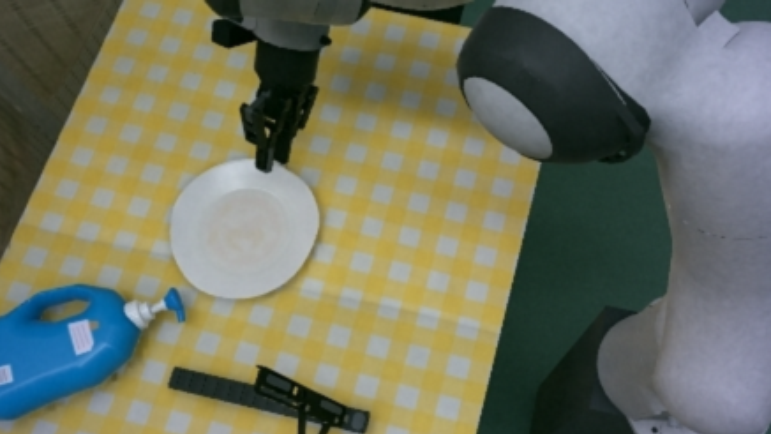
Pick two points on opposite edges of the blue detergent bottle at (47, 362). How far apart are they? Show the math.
True size ≈ 13.8 cm
Endpoints: (23, 302), (62, 398)
Size in the image = sqrt((62 - 23)^2 + (398 - 302)^2) = 104 px
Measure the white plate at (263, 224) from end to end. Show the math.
True size ≈ 20.4 cm
Endpoints: (171, 228), (317, 228)
Size in the image = 317 - 171 = 146 px
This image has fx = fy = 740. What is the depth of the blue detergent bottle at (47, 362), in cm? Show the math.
Depth = focal length * true size / size in the image = 740 * 13.8 / 104 = 98.2 cm
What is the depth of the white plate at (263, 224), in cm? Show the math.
Depth = focal length * true size / size in the image = 740 * 20.4 / 146 = 103.4 cm
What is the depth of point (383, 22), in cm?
114.6
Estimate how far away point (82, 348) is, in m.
0.927
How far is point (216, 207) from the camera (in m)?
1.051
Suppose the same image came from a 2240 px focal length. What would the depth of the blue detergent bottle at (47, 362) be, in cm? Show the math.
Depth = focal length * true size / size in the image = 2240 * 13.8 / 104 = 297.2 cm
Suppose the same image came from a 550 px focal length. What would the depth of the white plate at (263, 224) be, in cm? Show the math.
Depth = focal length * true size / size in the image = 550 * 20.4 / 146 = 76.8 cm
